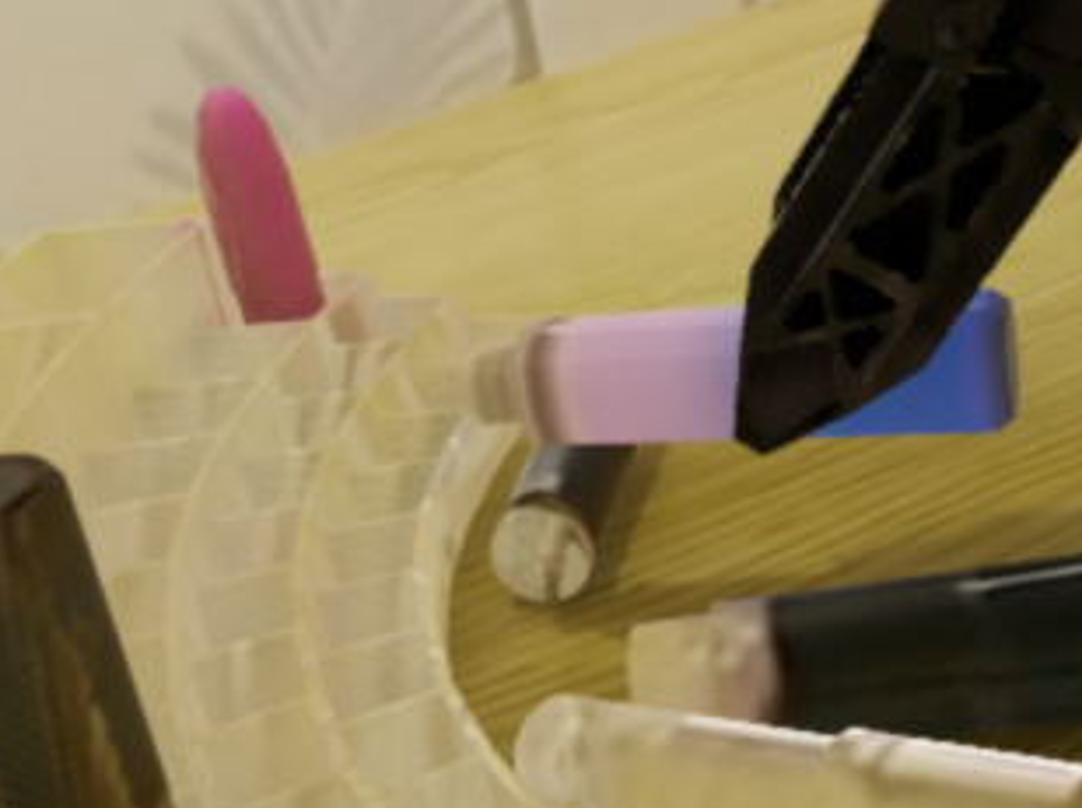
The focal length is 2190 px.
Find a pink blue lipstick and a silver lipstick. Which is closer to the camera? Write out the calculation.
Pink blue lipstick: pixel (670, 355), depth: about 33.5 cm
Silver lipstick: pixel (674, 757), depth: about 29.4 cm
Comparison: 29.4 < 33.5
Closer: silver lipstick
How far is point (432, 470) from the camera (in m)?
0.405
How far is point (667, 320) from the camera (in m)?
0.342
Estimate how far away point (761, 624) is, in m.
0.313
